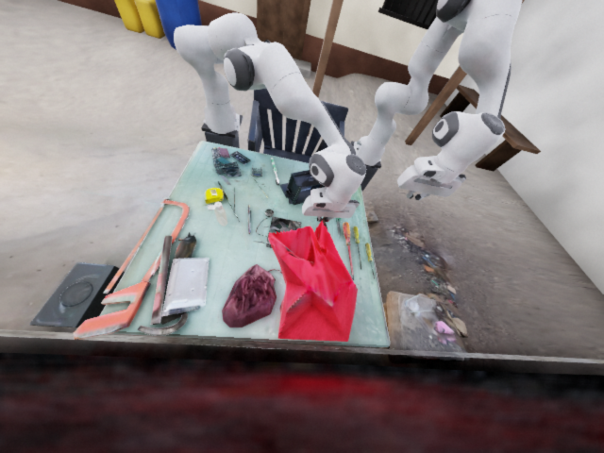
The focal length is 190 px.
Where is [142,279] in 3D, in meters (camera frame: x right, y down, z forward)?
(-0.478, 0.159, 0.561)

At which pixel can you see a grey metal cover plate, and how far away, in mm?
(192,270), 592 mm

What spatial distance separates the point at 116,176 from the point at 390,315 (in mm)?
2383

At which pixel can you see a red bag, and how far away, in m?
(327, 316), 0.453 m

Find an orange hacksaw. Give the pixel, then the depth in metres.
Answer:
(125, 318), 0.496 metres

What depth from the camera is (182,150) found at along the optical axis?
1.894 m

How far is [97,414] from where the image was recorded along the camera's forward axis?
193 millimetres

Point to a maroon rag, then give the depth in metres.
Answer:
[258,299], 0.575 metres

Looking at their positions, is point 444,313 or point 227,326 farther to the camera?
point 444,313

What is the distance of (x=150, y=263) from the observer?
0.595m

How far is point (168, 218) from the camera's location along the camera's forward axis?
68.9cm

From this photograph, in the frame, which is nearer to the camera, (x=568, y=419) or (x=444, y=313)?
(x=568, y=419)

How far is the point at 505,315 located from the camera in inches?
54.27

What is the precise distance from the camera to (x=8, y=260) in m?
1.114

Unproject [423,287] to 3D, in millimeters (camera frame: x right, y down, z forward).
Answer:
(903, 453, 1399)

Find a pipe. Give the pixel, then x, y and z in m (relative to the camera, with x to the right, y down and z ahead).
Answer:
(163, 263), at (-0.425, 0.115, 0.578)

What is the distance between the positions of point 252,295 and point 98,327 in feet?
1.244

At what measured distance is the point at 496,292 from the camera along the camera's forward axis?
1483 mm

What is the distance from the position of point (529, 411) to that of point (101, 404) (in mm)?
584

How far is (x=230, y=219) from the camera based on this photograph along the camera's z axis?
2.435 feet

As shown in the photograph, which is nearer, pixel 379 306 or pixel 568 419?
pixel 568 419

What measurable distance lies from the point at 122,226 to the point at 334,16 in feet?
7.877
